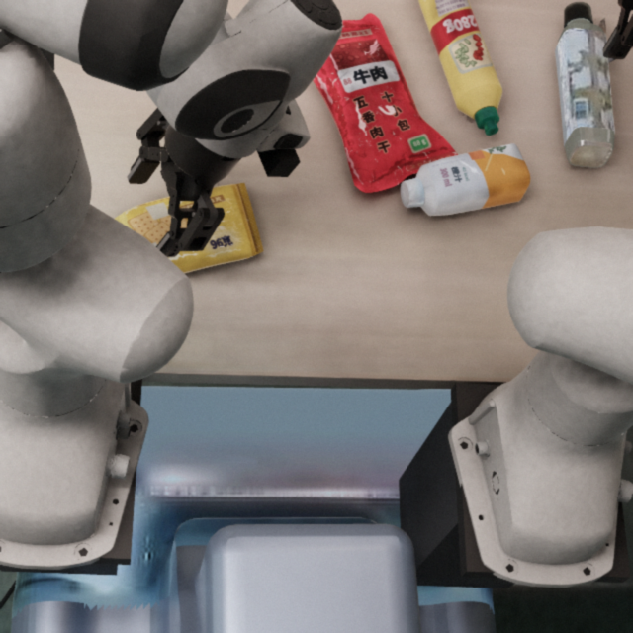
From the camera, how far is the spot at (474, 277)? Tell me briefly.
Around 1.38 m.
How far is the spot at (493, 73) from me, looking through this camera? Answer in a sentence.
The spot at (493, 73) sits about 1.45 m away.
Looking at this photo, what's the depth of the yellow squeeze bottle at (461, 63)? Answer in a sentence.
I'd say 1.45 m.
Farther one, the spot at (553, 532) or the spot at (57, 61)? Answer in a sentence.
The more distant is the spot at (57, 61).
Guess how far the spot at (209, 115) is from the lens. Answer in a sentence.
The depth is 1.00 m.
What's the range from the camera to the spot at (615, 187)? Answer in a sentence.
The depth is 1.47 m.
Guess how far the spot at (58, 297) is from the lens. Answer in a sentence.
The depth is 0.86 m.
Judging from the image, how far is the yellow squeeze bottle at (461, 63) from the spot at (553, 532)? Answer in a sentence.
They're about 0.58 m apart.
